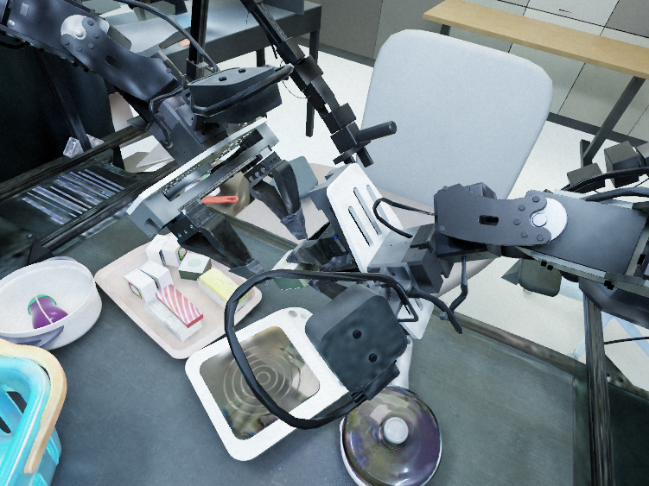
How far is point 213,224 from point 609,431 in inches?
22.03

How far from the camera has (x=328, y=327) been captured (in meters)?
0.202

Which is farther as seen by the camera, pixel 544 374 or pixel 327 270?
pixel 544 374

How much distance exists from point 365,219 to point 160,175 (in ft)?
2.060

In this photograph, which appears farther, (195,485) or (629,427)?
(629,427)

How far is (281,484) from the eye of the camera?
1.374 feet

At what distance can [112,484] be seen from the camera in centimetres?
41.5

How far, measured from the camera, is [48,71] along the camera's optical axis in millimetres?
696

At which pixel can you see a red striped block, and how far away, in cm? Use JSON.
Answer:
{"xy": [183, 306], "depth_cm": 53.7}

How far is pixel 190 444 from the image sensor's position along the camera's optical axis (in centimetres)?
44.5

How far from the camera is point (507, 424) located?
0.476 meters

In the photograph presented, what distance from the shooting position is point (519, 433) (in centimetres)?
46.8

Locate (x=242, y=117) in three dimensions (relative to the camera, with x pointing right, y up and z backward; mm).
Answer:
(-52, 82, -251)

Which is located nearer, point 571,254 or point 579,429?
point 571,254

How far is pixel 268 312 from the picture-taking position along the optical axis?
1.909ft

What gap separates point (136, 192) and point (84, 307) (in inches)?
11.76

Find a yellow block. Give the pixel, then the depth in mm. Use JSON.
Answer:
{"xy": [213, 280], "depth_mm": 573}

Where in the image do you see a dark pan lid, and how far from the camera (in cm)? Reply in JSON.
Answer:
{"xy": [386, 453], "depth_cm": 40.5}

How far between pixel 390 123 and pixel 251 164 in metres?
0.358

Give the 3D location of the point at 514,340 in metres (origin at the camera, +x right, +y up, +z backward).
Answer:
(0.310, -0.158, -0.572)
